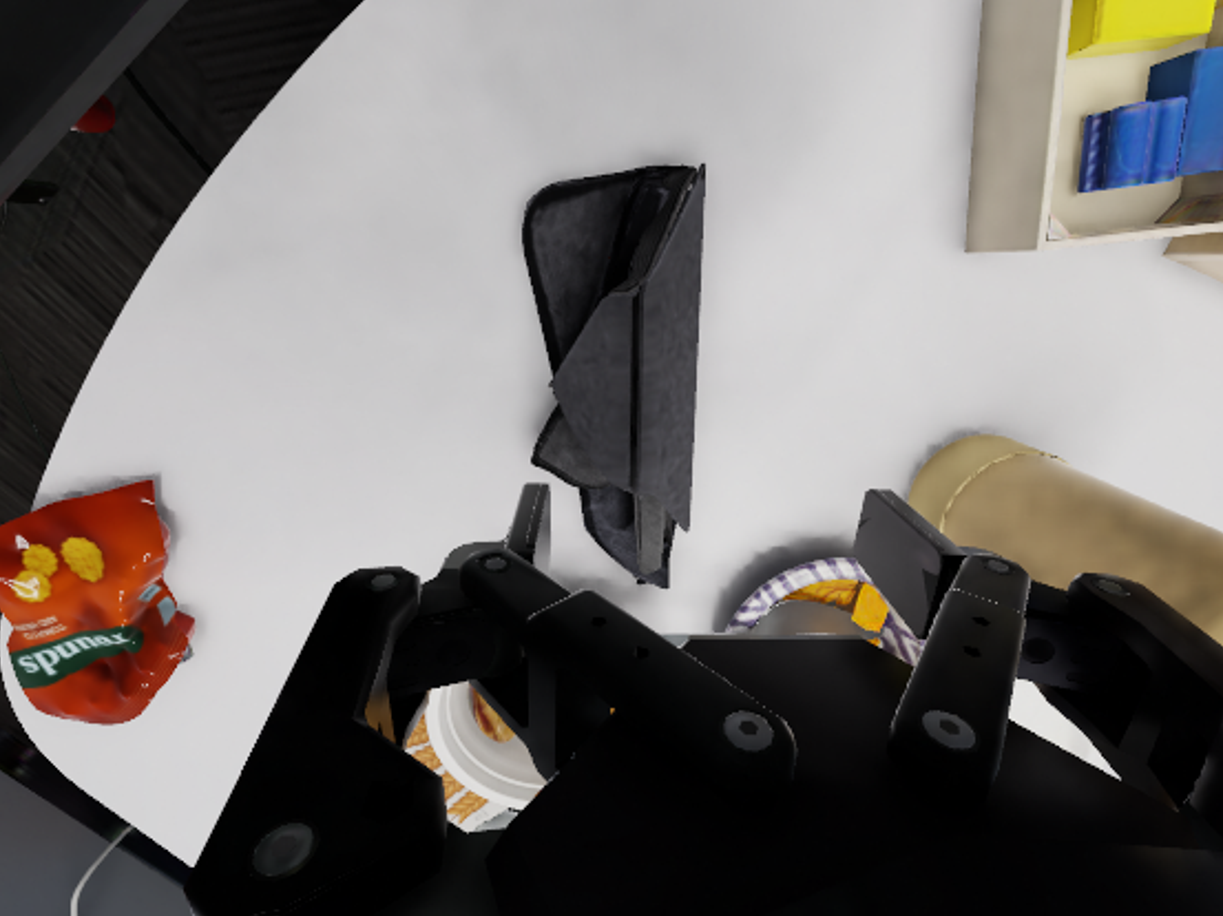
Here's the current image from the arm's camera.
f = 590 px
### What's the black cloth's width? A rough figure will do.
Somewhere near 9 centimetres.

### What would the black cloth measure tip to tip? A rough figure will do.
My estimate is 23 centimetres.

